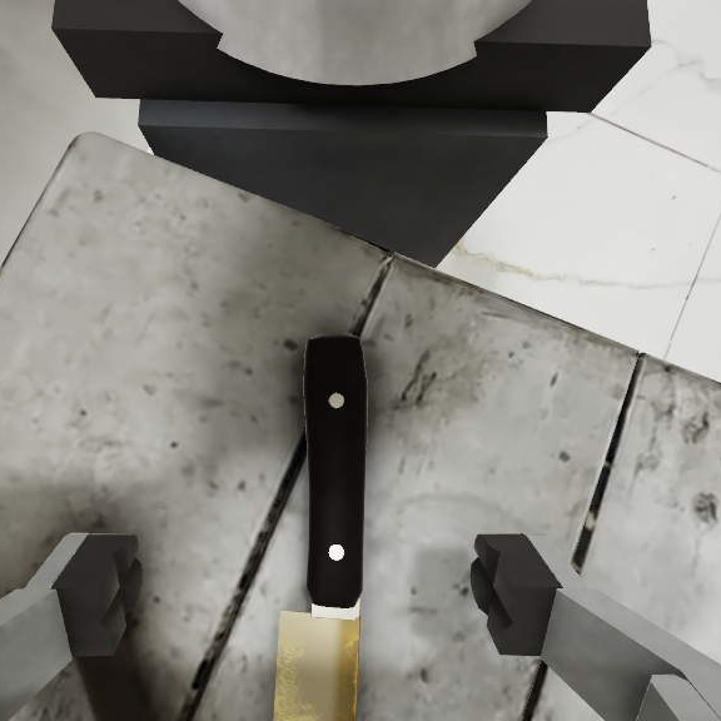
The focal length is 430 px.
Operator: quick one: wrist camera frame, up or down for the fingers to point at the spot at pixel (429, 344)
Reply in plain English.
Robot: Move up in the image.
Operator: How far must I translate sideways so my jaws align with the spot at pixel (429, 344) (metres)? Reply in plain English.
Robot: My estimate is 0.038 meters right.
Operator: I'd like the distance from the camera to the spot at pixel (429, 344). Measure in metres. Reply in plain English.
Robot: I'd estimate 0.133 meters.
